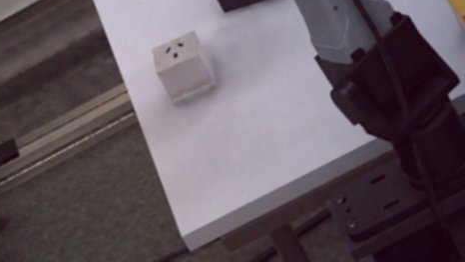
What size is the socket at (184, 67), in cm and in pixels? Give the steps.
True span ~ 6.4 cm
Opposite edges: (172, 40), (197, 97)
Span in pixels = sqrt((197 - 172)**2 + (97 - 40)**2) = 62 px
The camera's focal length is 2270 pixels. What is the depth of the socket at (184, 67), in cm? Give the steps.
Distance = focal length * true span / span in pixels = 2270 * 6.4 / 62 = 234.3 cm
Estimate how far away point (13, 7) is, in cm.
366.9
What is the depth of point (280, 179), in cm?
208.4
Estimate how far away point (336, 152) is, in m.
2.076
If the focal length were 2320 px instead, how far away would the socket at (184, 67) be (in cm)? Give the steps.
Distance = focal length * true span / span in pixels = 2320 * 6.4 / 62 = 239.5 cm
